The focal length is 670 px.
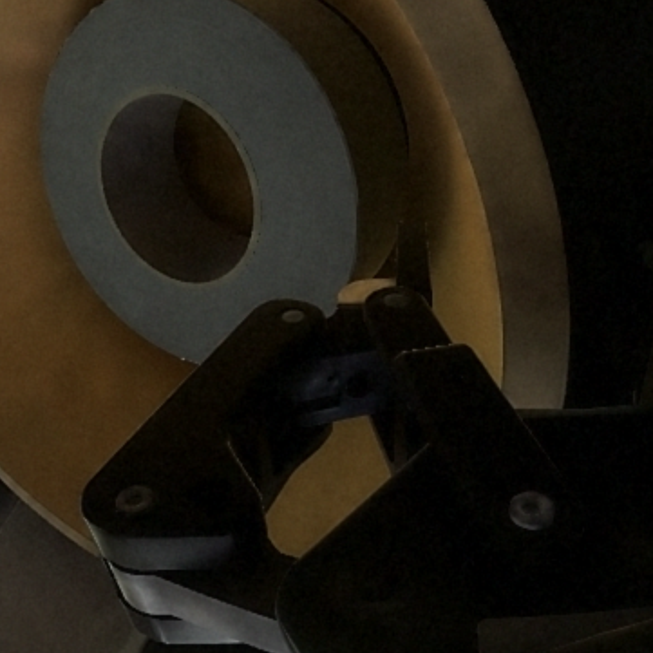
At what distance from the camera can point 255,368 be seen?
104 millimetres

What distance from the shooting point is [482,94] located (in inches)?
4.13

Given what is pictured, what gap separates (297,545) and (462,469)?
0.615 feet

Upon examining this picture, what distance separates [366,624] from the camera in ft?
0.217

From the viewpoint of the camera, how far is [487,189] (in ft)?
0.373

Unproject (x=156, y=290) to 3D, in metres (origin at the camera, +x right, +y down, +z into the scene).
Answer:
(-0.072, -0.014, 0.276)

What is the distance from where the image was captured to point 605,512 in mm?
76

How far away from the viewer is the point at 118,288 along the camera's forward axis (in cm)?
28.7

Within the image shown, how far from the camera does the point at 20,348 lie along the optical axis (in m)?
0.311

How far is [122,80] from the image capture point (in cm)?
23.3

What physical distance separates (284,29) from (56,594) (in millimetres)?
291

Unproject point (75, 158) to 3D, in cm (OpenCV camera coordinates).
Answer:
(-10.8, -6.8, 26.3)

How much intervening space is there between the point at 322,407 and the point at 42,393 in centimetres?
23.5

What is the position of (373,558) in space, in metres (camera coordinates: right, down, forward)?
(0.005, 0.027, 0.074)

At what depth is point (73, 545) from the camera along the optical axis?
32.5 cm
